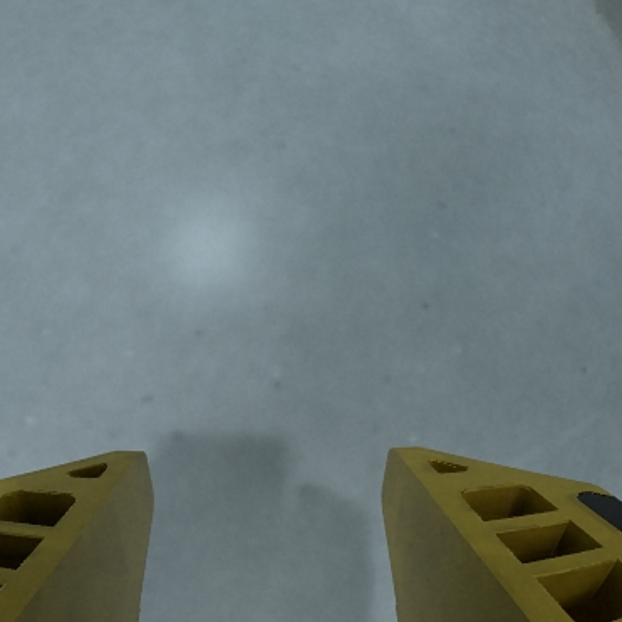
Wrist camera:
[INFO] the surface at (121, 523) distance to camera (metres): 0.07
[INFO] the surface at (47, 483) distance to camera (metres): 0.07
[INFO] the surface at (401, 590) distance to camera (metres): 0.08
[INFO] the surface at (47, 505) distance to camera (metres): 0.07
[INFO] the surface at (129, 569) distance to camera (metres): 0.08
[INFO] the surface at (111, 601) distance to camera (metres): 0.07
